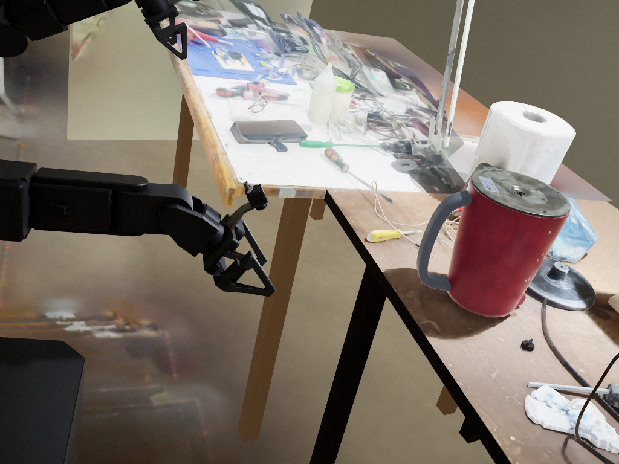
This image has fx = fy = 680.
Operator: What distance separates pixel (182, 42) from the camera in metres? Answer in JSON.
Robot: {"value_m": 1.44}
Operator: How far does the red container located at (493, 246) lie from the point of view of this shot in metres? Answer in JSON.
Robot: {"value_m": 1.03}
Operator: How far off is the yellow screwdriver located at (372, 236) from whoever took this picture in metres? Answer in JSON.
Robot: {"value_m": 1.24}
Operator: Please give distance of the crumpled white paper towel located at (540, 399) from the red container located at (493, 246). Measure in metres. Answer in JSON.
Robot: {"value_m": 0.23}
